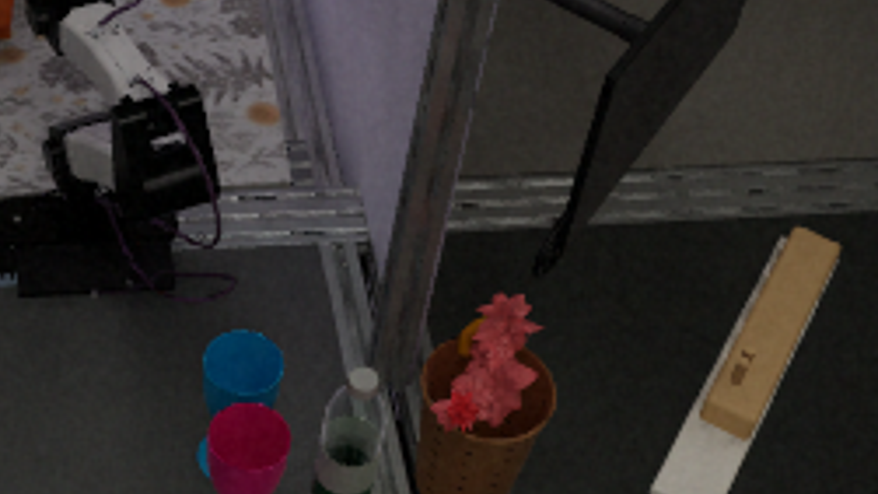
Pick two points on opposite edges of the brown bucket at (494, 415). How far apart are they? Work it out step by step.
True span: about 13.8 cm
Edges: (424, 406), (556, 406)
Span in the image = 556 - 424 = 132 px
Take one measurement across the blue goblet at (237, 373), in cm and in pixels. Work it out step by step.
True span: about 8.3 cm
Edges: (202, 373), (283, 373)
Span in the image = 283 - 202 = 81 px
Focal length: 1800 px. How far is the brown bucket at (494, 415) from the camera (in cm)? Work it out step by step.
Distance from the camera = focal length * true span / span in the image = 1800 * 13.8 / 132 = 188.2 cm
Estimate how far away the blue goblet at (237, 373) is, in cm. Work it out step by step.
Distance from the camera = focal length * true span / span in the image = 1800 * 8.3 / 81 = 184.4 cm
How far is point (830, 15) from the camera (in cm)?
249.0
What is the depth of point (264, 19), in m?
2.418
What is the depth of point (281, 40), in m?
2.392
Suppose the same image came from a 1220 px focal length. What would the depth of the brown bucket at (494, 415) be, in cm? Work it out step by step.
Distance from the camera = focal length * true span / span in the image = 1220 * 13.8 / 132 = 127.5 cm
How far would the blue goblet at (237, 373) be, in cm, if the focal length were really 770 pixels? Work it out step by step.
Distance from the camera = focal length * true span / span in the image = 770 * 8.3 / 81 = 78.9 cm
